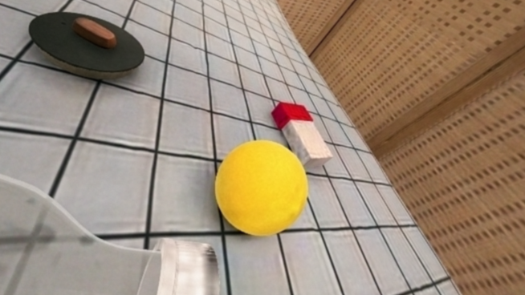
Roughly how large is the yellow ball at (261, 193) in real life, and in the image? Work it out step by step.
Real span: about 4.6 cm
Edges: (261, 140), (261, 235)
Span in the image = 235 - 140 = 95 px
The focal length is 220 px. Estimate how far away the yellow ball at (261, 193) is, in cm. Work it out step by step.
Depth = focal length * real span / span in the image = 220 * 4.6 / 95 = 10.7 cm
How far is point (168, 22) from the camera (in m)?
0.24
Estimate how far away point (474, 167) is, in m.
0.41
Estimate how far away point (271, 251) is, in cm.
12.8
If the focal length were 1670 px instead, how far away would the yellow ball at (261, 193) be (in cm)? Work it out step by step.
Depth = focal length * real span / span in the image = 1670 * 4.6 / 95 = 80.9 cm
